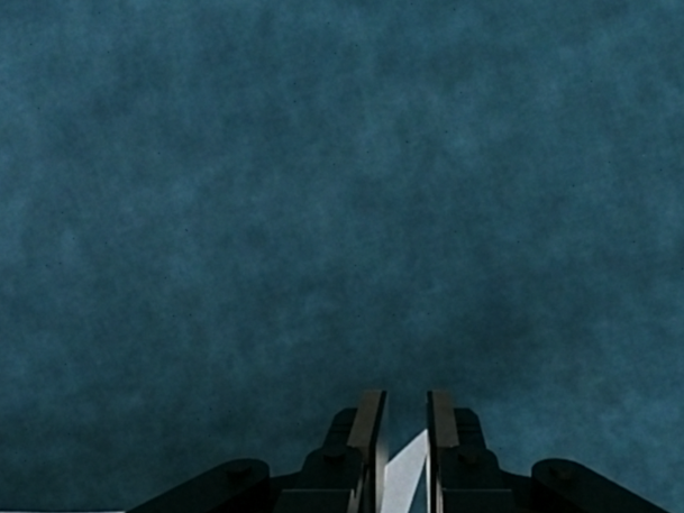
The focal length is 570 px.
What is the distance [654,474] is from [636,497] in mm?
92

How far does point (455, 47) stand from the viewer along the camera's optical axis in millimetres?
155

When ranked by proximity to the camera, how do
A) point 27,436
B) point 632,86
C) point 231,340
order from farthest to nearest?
point 27,436
point 231,340
point 632,86

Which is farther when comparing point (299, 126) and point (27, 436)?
point (27, 436)

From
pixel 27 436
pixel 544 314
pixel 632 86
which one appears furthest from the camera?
pixel 27 436

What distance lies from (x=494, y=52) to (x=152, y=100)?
0.10 metres

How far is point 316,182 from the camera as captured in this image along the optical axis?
0.572ft

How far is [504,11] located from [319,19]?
0.05 metres

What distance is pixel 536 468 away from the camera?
0.381 ft

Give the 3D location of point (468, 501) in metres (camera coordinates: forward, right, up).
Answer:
(0.098, 0.022, -0.040)

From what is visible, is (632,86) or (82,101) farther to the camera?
(82,101)

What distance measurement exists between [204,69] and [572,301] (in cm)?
13.1

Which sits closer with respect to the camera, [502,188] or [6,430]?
[502,188]

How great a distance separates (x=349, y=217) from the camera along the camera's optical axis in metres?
0.17

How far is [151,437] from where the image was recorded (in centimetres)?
21.0

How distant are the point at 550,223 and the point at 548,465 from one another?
73 millimetres

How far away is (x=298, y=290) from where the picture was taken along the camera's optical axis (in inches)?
7.29

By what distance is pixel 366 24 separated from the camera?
6.23 inches

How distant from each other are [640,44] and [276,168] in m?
0.11

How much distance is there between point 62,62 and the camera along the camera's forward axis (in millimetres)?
180

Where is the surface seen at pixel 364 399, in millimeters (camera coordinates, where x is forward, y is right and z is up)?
(160, 7, -38)

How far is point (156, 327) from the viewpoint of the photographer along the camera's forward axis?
198 mm

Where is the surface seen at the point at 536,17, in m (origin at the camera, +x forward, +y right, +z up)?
(0.148, 0.055, 0.067)
